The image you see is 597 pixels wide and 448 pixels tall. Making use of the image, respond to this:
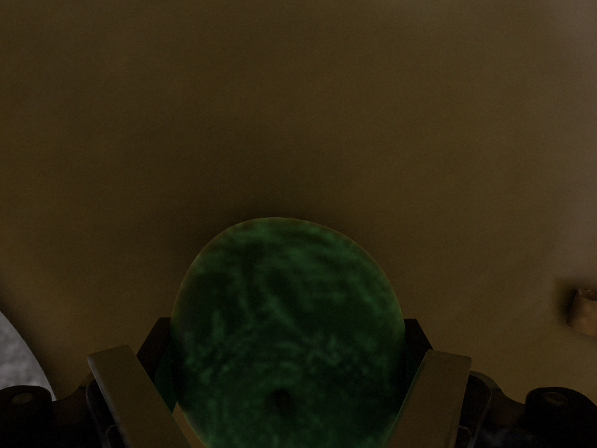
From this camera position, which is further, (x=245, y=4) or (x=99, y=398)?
(x=245, y=4)

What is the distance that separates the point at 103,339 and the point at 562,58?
21.2 centimetres

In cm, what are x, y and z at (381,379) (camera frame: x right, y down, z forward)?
(2.1, 3.9, 13.7)

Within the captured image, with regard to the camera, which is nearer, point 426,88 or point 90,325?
point 426,88

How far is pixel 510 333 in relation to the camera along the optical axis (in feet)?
0.754

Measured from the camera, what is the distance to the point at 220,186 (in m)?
0.210

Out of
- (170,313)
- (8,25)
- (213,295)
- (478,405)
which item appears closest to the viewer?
(478,405)

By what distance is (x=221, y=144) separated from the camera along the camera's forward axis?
0.676ft

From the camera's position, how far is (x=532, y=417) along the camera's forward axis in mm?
118

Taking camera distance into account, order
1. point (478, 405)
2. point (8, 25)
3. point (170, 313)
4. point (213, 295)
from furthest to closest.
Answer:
point (170, 313), point (8, 25), point (213, 295), point (478, 405)

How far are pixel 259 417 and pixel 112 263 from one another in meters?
0.108

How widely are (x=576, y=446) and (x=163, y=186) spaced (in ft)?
0.524

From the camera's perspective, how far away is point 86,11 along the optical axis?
0.632 ft

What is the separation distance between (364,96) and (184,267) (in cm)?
9.8

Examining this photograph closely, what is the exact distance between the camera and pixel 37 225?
0.213 metres

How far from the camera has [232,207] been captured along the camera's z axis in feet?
0.698

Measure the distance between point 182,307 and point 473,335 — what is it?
0.446ft

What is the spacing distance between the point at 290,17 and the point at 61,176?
10.6cm

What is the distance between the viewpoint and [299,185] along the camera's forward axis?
21.1 cm

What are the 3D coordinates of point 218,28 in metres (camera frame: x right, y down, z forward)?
(-0.029, -0.071, 0.195)

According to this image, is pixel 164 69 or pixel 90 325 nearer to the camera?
pixel 164 69

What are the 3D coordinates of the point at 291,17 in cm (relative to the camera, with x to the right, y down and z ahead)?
(-0.2, -7.4, 19.5)

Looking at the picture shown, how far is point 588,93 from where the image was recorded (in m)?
0.205
